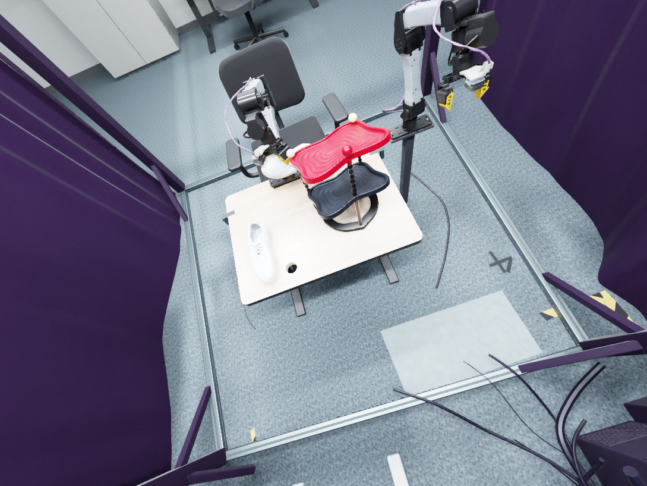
Can you tell how far the shoe rack near (339, 188) is from the camera? No need to be exact.
=> Around 1.1 m.
What's the depth to the white sneaker near (265, 273)? No need to be exact.
=> Around 1.1 m.
How far is the spot at (102, 263) to the spot at (526, 67)? No need to be exact.
=> Around 2.6 m.
Does the camera see the spot at (272, 101) at a greater distance than the spot at (526, 67)? (Y/N)
=> N.
Please tell me the depth of the spot at (195, 194) as seen from the camera. No need to be exact.
=> Around 2.3 m.
How far away from the viewer does the spot at (102, 263) sit? No need to be exact.
=> Around 1.5 m.
From where the camera stands, is the spot at (252, 417) or the spot at (637, 40) closer?
=> The spot at (637, 40).
